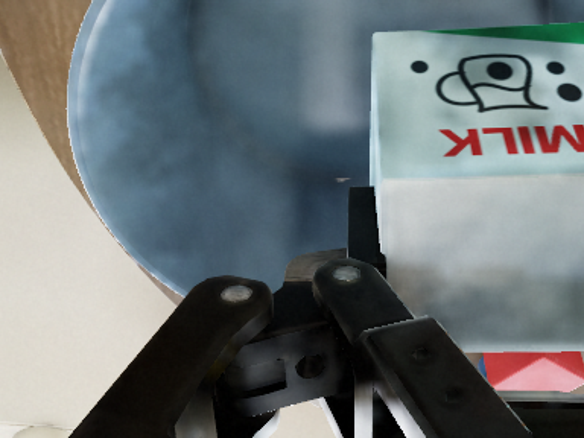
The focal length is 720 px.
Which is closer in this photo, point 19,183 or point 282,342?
point 282,342

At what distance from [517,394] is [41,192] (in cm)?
106.1

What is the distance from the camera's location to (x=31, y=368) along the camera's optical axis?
0.874m

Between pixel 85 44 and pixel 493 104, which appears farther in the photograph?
pixel 85 44

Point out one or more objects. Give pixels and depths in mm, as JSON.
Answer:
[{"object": "house shaped box", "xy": [549, 212], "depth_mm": 130}]

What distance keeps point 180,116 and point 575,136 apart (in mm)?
150

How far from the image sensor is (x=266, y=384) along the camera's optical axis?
124 mm

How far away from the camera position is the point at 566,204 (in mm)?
130

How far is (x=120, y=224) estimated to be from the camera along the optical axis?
22.9cm

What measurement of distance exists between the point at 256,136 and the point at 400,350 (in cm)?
19.4

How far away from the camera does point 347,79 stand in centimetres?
26.1

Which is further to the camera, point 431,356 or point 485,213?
point 485,213

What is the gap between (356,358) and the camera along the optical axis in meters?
0.103

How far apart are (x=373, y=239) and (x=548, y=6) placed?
0.454 ft

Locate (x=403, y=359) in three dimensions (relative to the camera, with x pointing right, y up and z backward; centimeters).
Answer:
(1.5, -1.8, -9.3)

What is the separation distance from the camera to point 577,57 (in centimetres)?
15.5

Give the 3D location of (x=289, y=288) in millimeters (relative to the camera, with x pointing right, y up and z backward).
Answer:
(0, -12, -130)

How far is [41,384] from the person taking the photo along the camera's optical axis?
862 millimetres
